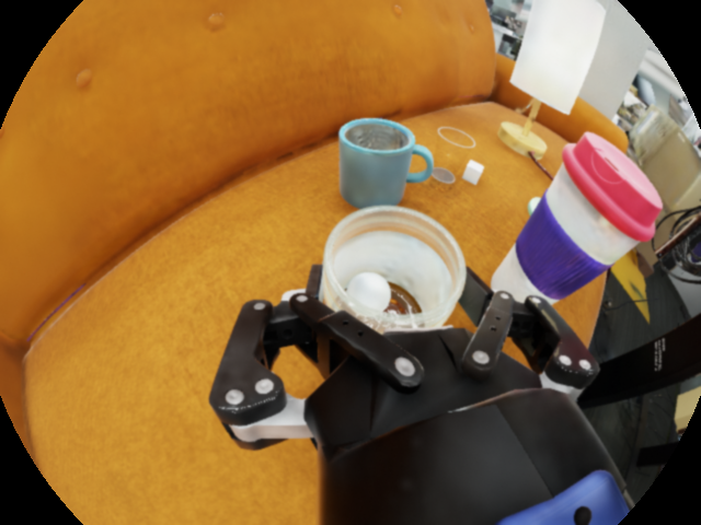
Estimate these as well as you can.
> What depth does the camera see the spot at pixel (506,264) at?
21.9 cm
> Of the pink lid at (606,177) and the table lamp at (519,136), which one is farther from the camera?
The table lamp
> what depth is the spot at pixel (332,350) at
9.2 cm
